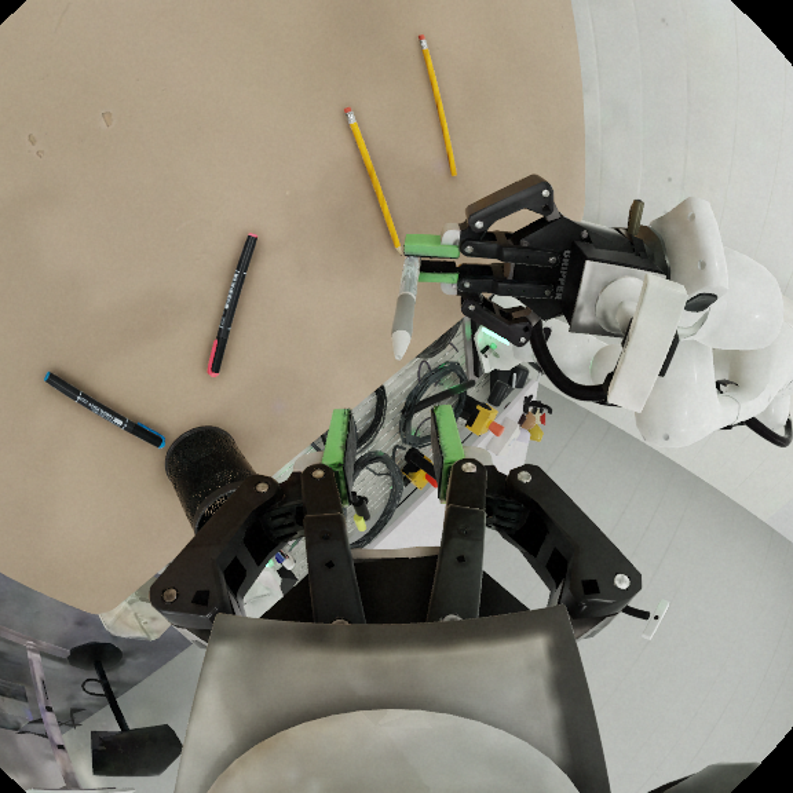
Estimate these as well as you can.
> How far away along the pointing direction is the yellow pencil at (435, 91) from the gripper fingertips? Roughly is fine.
31 centimeters
> Camera-to-point (132, 441) range? Roughly is fine.
29 centimeters
> State the lateral offset of the yellow pencil at (435, 91) with respect to the gripper tips. Roughly is fine.
5 centimeters right
> lateral offset of point (77, 481) from the gripper fingers? Roughly is fine.
29 centimeters left
> Gripper-to-point (132, 441) alignment offset, please. Roughly is fine.
24 centimeters left, 9 centimeters down
> Across and up/down, how far is point (450, 110) from where the TCP is pointing? Roughly is fine.
8 centimeters right, 21 centimeters up
